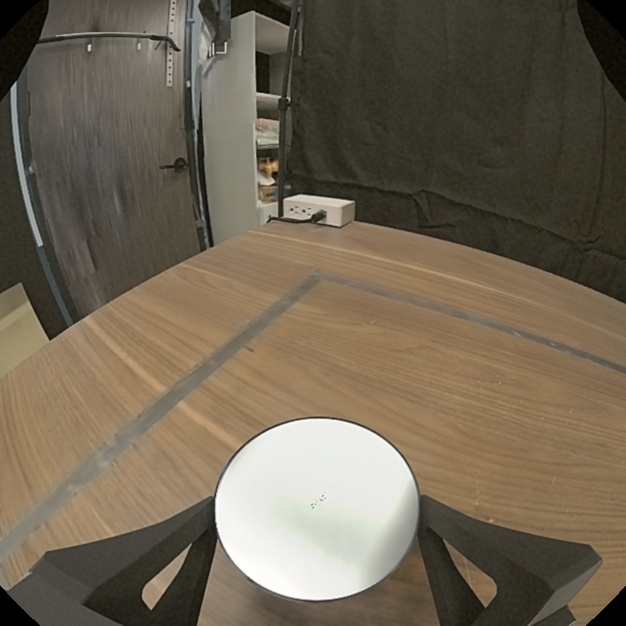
**Tell me how far into the scene the round white lid located at (x=289, y=488) sits, measured from the camera.
(A) 0.10 m
(B) 0.20 m**
(A)

**Distance of the surface at (x=481, y=402) from the lens?
(A) 0.20 m
(B) 0.11 m
(C) 0.35 m
(D) 0.62 m**
(A)

**I need to know: is the surface at (x=267, y=332) over 0.4 m from the camera?
(A) Yes
(B) No**
(B)

**From the camera's viewpoint, is the surface at (x=426, y=593) closer in than the white box located at (x=328, y=207)?
(A) No
(B) Yes**
(B)

